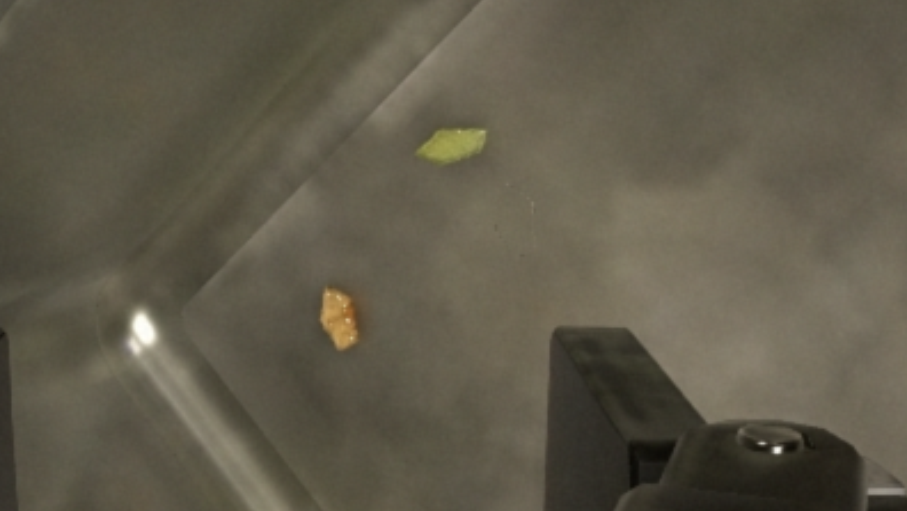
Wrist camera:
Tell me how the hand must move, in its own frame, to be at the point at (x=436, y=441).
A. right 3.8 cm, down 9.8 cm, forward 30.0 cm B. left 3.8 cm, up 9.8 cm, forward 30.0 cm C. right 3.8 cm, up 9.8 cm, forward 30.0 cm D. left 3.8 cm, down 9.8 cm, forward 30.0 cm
A. right 3.8 cm, down 9.8 cm, forward 30.0 cm
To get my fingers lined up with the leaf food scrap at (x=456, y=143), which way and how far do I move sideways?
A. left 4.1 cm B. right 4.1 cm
B. right 4.1 cm
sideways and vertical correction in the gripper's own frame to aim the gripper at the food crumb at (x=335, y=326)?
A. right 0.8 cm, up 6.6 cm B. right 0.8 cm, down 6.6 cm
B. right 0.8 cm, down 6.6 cm
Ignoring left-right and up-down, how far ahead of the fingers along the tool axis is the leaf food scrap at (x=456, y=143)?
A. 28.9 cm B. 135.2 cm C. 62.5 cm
A. 28.9 cm
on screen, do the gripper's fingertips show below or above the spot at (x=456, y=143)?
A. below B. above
A. below
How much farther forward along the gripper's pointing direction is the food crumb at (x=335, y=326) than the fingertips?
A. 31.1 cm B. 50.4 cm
A. 31.1 cm
